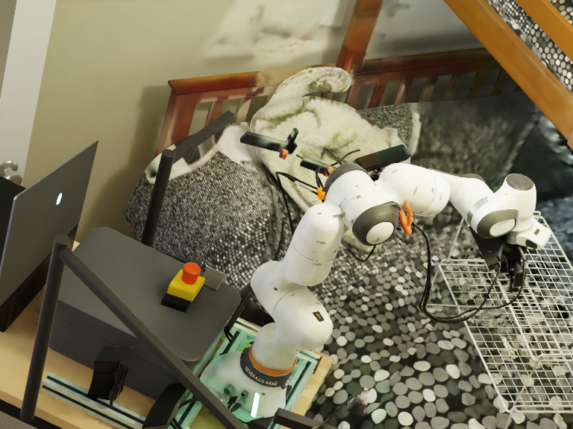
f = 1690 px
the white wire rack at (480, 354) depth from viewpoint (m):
4.4
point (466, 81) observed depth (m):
5.8
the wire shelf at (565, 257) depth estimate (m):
4.5
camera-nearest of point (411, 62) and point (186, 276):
point (186, 276)
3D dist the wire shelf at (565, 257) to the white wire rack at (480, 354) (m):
0.4
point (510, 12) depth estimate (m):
4.6
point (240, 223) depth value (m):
4.9
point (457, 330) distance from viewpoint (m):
4.7
